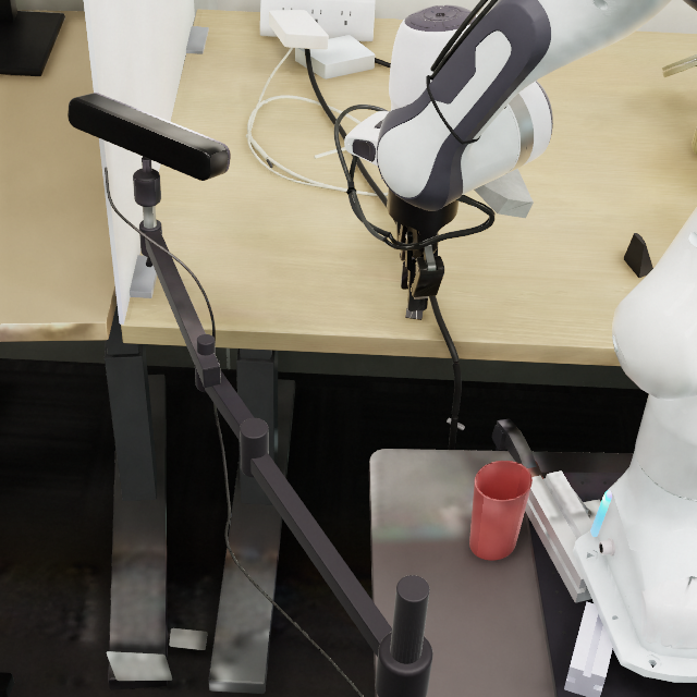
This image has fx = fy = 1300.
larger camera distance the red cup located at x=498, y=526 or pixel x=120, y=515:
Pixel x=120, y=515
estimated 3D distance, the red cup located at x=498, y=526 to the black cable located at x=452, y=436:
0.22 metres
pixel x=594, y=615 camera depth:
1.26 metres
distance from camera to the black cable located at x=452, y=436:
1.53 metres
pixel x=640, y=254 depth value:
1.57 metres
